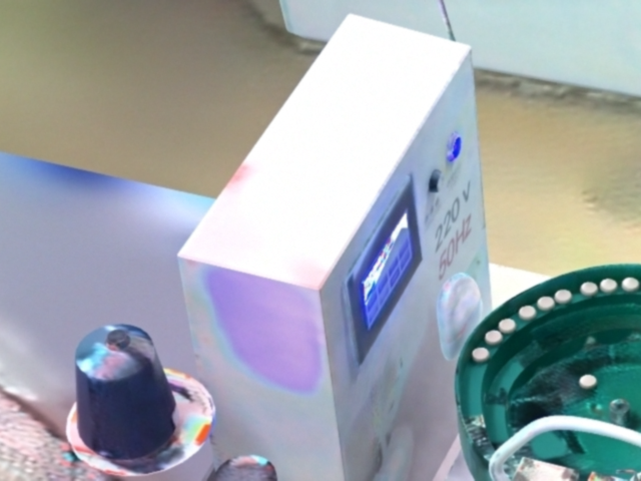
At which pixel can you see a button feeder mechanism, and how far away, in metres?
[530,472], 2.489 metres

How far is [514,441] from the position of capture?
2.45 meters

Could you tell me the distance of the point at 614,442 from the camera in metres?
2.62

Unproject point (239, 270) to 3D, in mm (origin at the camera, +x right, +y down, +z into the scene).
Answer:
(-68, 25, 2503)

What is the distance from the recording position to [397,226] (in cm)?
260.3

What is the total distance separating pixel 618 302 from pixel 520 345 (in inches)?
3.92

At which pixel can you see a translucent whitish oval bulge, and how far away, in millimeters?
(467, 317), 2676 millimeters

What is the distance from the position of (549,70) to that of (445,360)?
1.67 m

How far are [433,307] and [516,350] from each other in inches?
3.94

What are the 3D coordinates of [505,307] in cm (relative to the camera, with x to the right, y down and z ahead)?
(16.6, 6.0, 268.4)

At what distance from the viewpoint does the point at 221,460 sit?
2688 millimetres

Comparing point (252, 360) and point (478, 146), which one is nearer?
point (252, 360)

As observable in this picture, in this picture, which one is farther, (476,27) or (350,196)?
(476,27)

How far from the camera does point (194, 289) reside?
8.345ft

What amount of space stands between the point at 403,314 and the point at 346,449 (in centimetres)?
14.2

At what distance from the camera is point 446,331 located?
2660mm

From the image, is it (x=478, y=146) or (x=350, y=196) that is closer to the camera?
(x=350, y=196)

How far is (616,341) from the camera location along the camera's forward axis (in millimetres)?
2713

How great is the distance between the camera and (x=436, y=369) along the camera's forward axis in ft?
9.17
